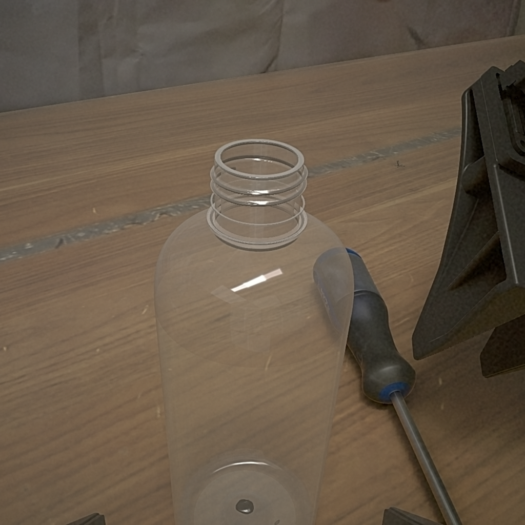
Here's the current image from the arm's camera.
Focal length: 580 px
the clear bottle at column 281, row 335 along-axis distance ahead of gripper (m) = 0.02
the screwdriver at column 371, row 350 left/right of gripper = right
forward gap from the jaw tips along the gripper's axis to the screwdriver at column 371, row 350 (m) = 0.15
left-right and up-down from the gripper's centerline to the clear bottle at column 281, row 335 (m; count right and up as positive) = 0.01, 0.04
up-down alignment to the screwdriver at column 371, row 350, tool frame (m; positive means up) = -0.05
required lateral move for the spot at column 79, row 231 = left
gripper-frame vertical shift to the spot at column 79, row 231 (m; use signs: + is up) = -0.04
